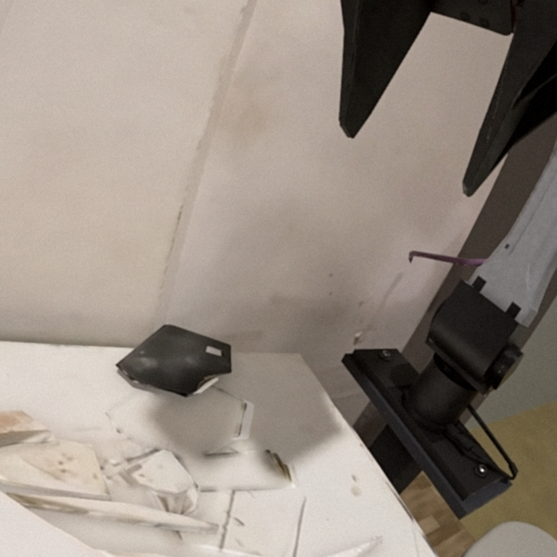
Question: I need to know which of point 470,487 and point 40,429 is farther from the camera.
Answer: point 470,487

Question: is point 502,138 nearer to camera compared to point 74,470
Answer: yes

Question: What distance is point 446,452 from the camera at, in millimeters? Number only.
Answer: 342

Question: i need the depth for point 493,381
Give it in millimeters. Number only.
Answer: 315

Question: How far away does point 173,522 sit from the point where this was shot, in millimeters? Number only.
Answer: 209

Question: Let me check the distance from point 446,452 to point 74,470. Give it in millimeters. Number only.
Answer: 321

Question: In the actual world, point 470,487 is how far from point 40,429, in millimeters? Number only.
Answer: 353

Question: Calculate the distance from point 493,381 to point 173,522. Give it in millimeters. Number only.
Answer: 281

